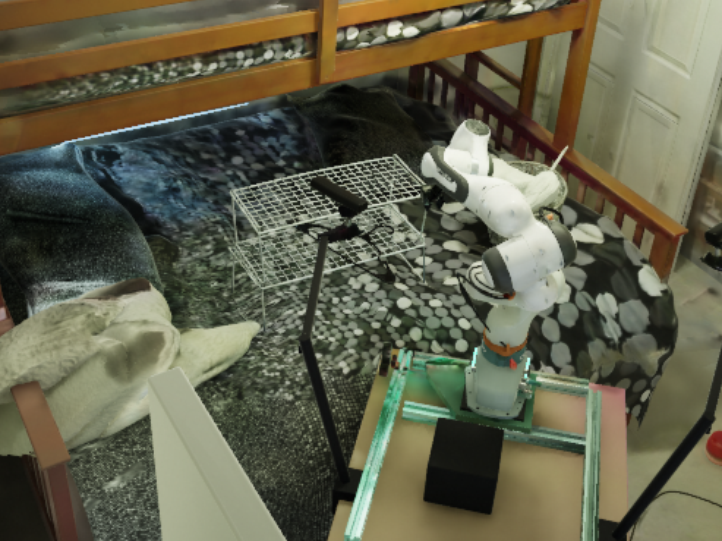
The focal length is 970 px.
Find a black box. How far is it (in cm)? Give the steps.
Pixel: (462, 465)
Edges: (455, 508), (472, 423)
Size in the image = sqrt((472 - 455)^2 + (508 - 423)^2) = 87 px
Actual size ≈ 20.6 cm
Depth = focal length * actual size / size in the image = 970 * 20.6 / 87 = 229.7 cm
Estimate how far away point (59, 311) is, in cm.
251.3
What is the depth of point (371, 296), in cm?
299.4
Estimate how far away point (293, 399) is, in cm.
269.3
